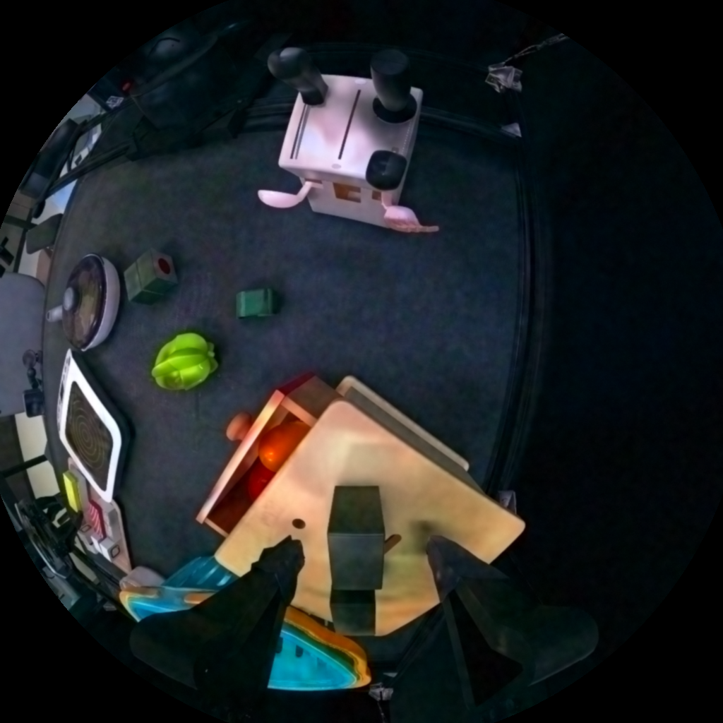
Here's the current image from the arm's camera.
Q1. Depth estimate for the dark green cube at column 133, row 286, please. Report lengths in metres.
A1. about 0.185 metres

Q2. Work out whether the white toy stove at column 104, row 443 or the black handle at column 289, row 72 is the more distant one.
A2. the white toy stove

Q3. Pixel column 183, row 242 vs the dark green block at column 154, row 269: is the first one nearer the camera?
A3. no

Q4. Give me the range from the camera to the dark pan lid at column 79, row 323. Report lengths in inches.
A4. about 7.1 inches

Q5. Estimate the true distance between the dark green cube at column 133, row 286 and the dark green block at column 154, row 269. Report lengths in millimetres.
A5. about 33 millimetres

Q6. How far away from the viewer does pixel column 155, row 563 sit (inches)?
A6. about 9.8 inches

